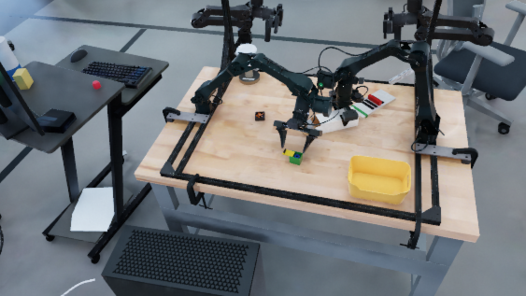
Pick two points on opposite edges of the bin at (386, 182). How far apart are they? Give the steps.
True size ≈ 15.1 cm
Edges: (376, 200), (382, 158)
Apparent size = √((382 − 376)² + (200 − 158)²) = 42 px
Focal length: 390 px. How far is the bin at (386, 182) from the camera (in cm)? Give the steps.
Distance = focal length × true size / apparent size = 390 × 15.1 / 42 = 140.2 cm
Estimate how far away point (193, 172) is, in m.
1.499
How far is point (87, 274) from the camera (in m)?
2.152
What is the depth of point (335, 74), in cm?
145.6
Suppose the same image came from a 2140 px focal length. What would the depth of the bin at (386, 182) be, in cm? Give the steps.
Distance = focal length × true size / apparent size = 2140 × 15.1 / 42 = 769.4 cm
